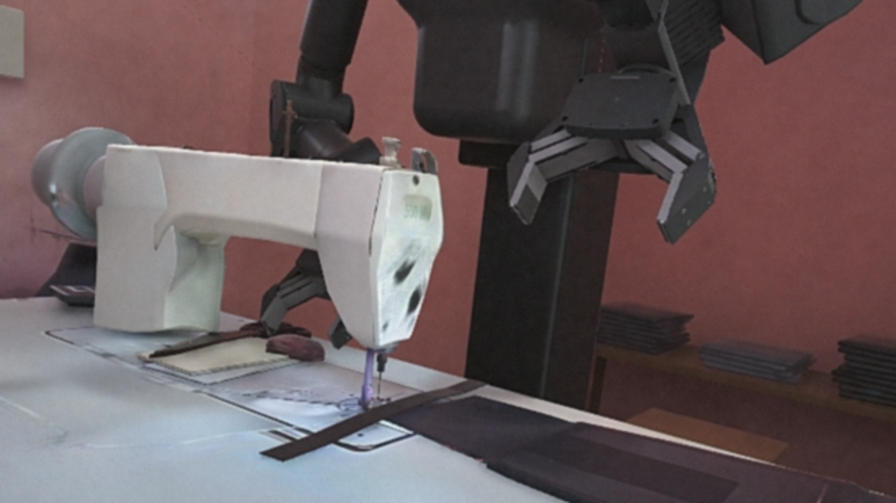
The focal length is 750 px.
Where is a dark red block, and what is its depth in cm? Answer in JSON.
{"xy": [315, 349], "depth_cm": 82.9}
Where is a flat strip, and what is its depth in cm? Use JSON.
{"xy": [391, 408], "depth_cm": 67.3}
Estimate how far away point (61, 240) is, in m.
1.459
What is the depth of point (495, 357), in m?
1.166
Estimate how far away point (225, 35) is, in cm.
167.0
